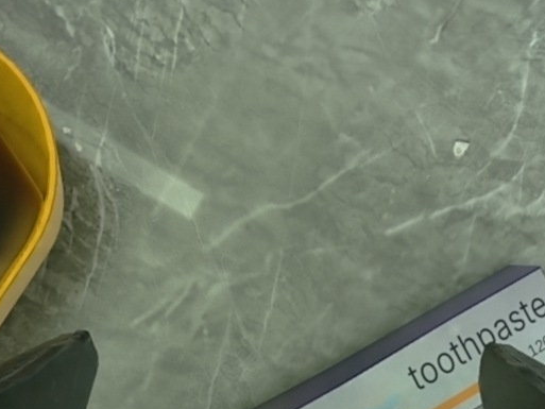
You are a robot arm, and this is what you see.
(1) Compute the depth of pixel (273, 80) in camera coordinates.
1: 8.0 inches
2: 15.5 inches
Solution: 2
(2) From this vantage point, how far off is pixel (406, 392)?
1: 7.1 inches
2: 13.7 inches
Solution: 2
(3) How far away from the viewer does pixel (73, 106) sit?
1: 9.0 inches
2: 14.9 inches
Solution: 2
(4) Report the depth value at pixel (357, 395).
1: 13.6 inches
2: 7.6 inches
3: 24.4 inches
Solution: 1
